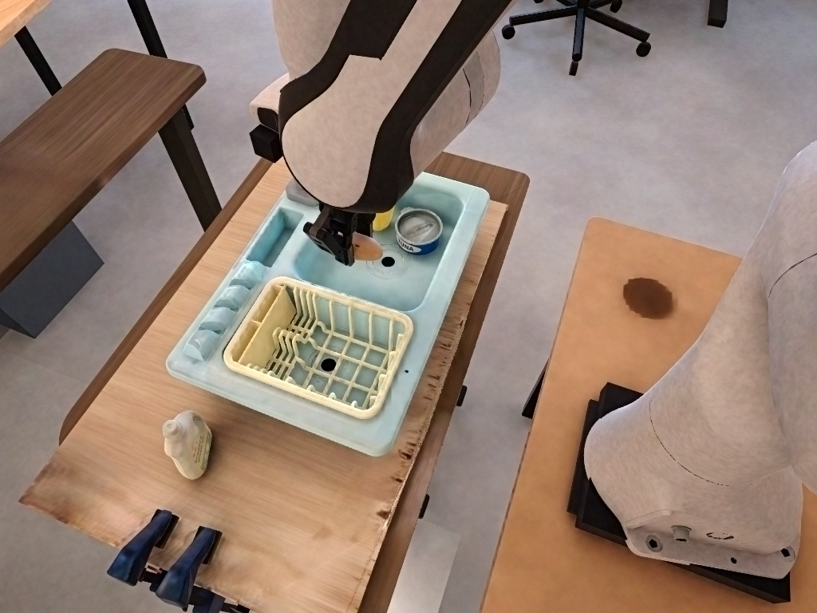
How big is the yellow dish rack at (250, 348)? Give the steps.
Actual size ≈ 18.3 cm
Edge pixels: (246, 315), (395, 371)
Apparent size = sqrt((395 - 246)^2 + (371 - 315)^2) = 159 px
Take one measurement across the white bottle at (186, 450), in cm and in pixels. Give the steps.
Actual size ≈ 6.7 cm
Edge pixels: (182, 474), (193, 411)
Apparent size = sqrt((193 - 182)^2 + (474 - 411)^2) = 64 px
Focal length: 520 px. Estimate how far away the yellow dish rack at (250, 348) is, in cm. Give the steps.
Distance = focal length * actual size / apparent size = 520 * 18.3 / 159 = 59.8 cm
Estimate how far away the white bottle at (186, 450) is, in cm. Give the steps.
Distance = focal length * actual size / apparent size = 520 * 6.7 / 64 = 54.4 cm
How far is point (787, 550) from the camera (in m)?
0.529
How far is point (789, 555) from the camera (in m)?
0.527
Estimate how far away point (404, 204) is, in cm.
76.0
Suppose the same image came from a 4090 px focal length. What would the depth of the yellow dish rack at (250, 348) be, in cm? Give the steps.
Distance = focal length * actual size / apparent size = 4090 * 18.3 / 159 = 470.7 cm
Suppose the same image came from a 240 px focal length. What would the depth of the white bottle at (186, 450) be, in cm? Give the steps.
Distance = focal length * actual size / apparent size = 240 * 6.7 / 64 = 25.1 cm
